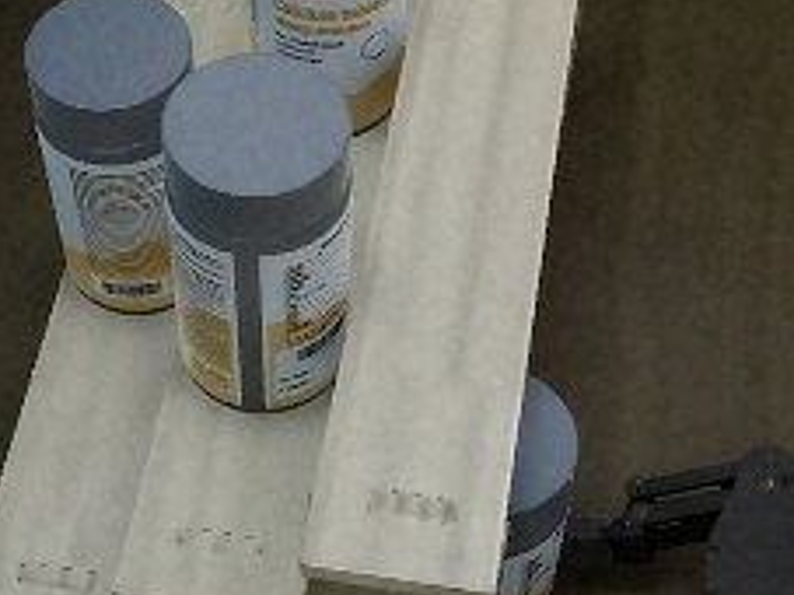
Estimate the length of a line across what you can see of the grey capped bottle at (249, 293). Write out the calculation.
Real size ≈ 5.1 cm
Edges: (175, 298), (349, 288)
Size in pixels = √((349 - 175)² + (298 - 288)²) = 174 px
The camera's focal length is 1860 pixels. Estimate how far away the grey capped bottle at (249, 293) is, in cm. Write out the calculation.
Distance = focal length · real size / size in pixels = 1860 · 5.1 / 174 = 54.5 cm
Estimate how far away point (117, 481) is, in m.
0.606
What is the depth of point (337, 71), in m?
0.608
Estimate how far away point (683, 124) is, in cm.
75.1
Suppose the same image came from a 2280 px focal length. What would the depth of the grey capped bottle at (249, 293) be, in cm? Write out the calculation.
Distance = focal length · real size / size in pixels = 2280 · 5.1 / 174 = 66.8 cm
